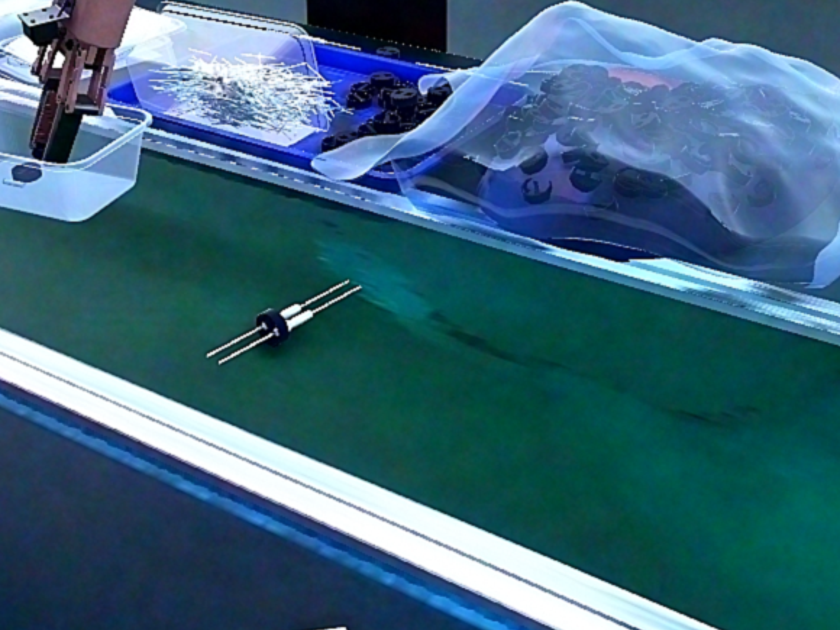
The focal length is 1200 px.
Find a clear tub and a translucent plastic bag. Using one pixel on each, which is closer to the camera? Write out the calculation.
Clear tub: pixel (249, 97), depth ≈ 106.4 cm
Translucent plastic bag: pixel (562, 118), depth ≈ 88.5 cm
Comparison: 88.5 < 106.4
Closer to the camera: translucent plastic bag
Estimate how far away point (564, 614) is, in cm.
61.0
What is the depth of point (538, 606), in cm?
61.5
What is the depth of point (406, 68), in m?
1.277
